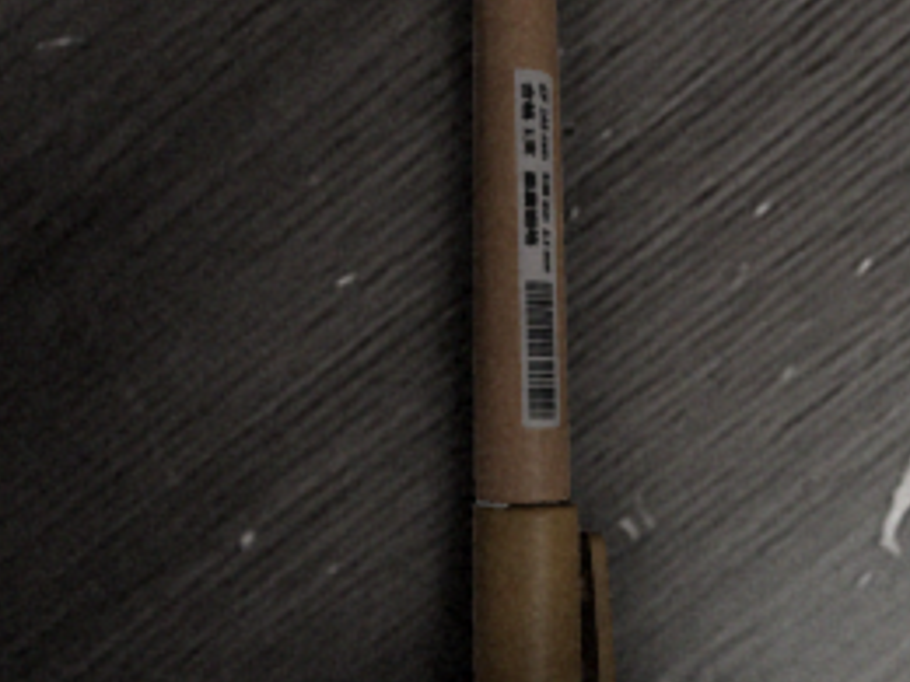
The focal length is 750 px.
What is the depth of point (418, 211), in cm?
10.0
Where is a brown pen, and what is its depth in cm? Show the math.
Pixel: (526, 68)
Opposite edges: (473, 175), (563, 173)
Size in pixels = sqrt((563 - 473)^2 + (175 - 173)^2) = 90 px
Actual size: about 1.1 cm
Distance = focal length * actual size / size in pixels = 750 * 1.1 / 90 = 9.2 cm
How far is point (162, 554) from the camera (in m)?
0.100
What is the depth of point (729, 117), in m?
0.099
